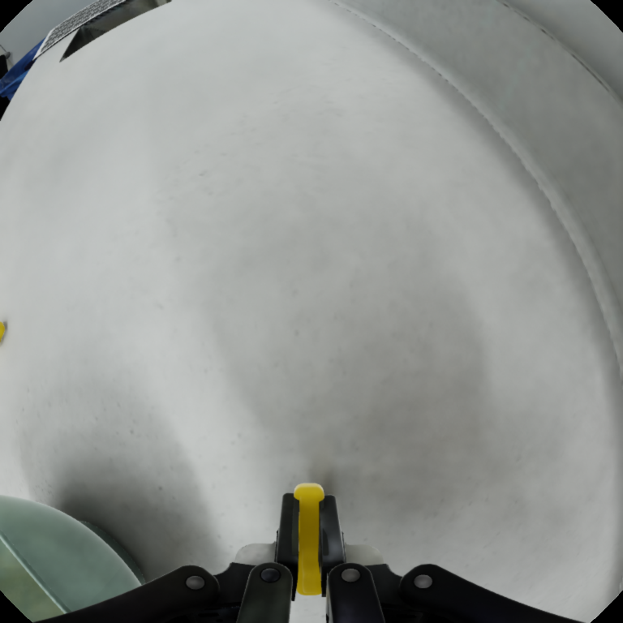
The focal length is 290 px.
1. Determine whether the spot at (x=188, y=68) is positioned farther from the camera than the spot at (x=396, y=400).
Yes.
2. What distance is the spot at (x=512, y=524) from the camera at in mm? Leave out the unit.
115
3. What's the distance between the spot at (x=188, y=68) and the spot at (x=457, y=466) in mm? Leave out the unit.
386
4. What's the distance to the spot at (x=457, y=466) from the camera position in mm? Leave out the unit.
126
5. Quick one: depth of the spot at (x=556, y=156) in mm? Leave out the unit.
138
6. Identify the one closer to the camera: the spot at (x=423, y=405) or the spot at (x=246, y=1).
spot at (x=423, y=405)
